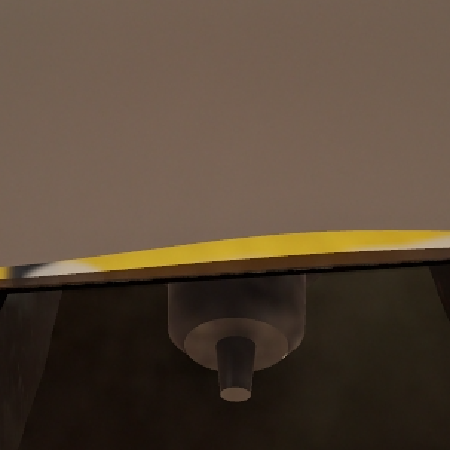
Projected onto the approach axis, the distance from the fingertips to the point at column 49, row 377 comes to 0.8 centimetres.
The side-to-side move that centers the gripper on the point at column 49, row 377 is 4.1 centimetres to the left.
Relative to the gripper, the point at column 397, row 330 is on the right.
